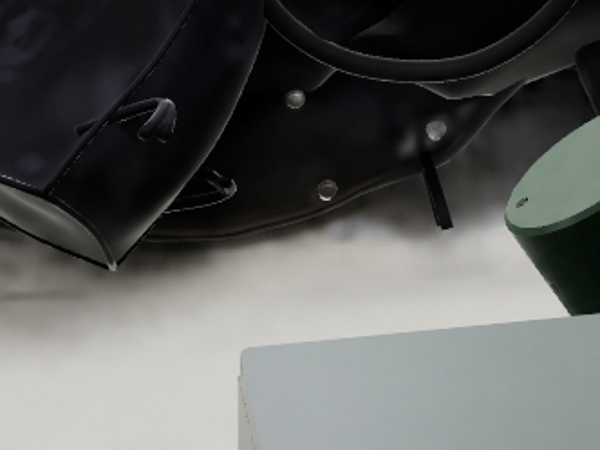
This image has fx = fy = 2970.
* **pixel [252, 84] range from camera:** 4 feet.
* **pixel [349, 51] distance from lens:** 4 feet.
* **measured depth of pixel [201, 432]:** 4 feet.
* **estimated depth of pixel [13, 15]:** 4 feet.
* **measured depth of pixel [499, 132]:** 5 feet.
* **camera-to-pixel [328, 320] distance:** 4 feet.
